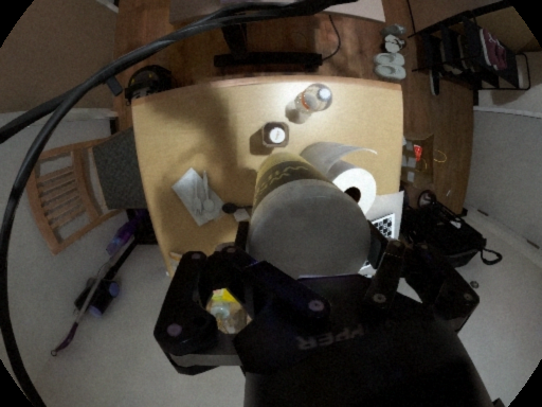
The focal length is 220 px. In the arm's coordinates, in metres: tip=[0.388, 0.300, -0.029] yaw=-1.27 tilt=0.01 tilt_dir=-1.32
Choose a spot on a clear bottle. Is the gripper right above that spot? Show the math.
Clear bottle: pixel (307, 100)
Spot straight below the gripper: (302, 222)
Offset right in the image ~ 0.065 m
Offset up in the image ~ 0.138 m
Image right, in the arm's axes = (cos(yaw), sin(yaw)) = (cos(-1.27), sin(-1.27)) = (0.296, -0.955)
Image up, in the arm's axes = (-sin(yaw), cos(yaw)) = (0.955, 0.296)
Move = offset right * image right + offset up * image up = 0.065 * (0.296, -0.955) + 0.138 * (0.955, 0.296) = (0.151, -0.021) m
Target = tip + move = (0.388, 0.300) + (0.151, -0.021) = (0.539, 0.279) m
Distance to move = sqrt(0.151**2 + (-0.021)**2) = 0.152 m
Lined up (within 0.02 m)? 0.152 >= 0.02, so no
